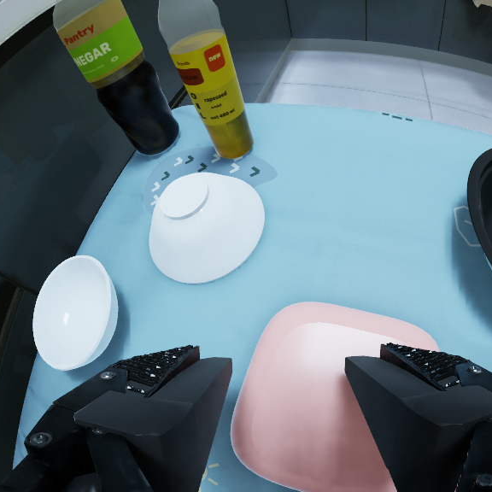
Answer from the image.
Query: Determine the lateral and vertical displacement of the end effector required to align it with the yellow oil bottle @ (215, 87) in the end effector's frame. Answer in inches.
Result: left: 2.2; up: 7.4
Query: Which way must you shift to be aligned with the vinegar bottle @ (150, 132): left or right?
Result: left
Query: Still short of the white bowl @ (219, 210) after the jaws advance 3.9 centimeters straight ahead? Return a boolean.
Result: true
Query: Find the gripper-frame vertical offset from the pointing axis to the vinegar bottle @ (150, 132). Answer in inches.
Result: up: 7.4
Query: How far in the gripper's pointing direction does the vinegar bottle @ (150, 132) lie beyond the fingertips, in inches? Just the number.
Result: 5.3
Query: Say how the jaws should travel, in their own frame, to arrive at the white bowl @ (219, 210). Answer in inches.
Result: left: 1.9; up: 3.4; forward: 2.7
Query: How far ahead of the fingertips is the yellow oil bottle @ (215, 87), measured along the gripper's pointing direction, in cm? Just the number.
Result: 6.0
